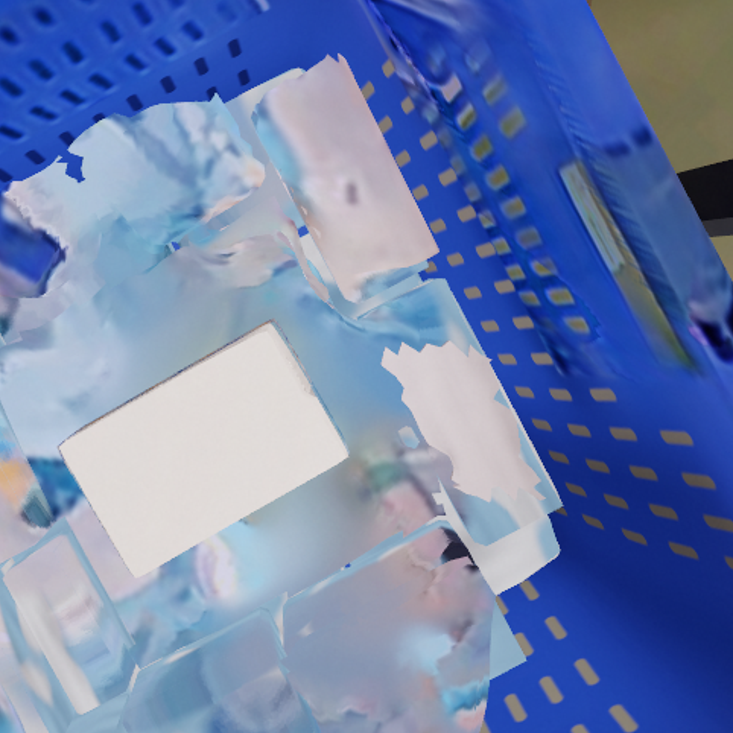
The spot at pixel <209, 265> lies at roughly 691 mm from the camera.
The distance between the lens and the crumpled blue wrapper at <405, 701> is 614 mm.
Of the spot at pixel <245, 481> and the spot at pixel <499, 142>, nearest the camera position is the spot at pixel <499, 142>.
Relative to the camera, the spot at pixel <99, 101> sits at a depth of 637 mm.
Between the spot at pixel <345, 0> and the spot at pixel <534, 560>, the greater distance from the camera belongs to the spot at pixel <534, 560>.
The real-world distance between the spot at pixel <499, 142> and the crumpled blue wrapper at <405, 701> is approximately 301 mm.
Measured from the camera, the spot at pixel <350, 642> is 615 mm away.
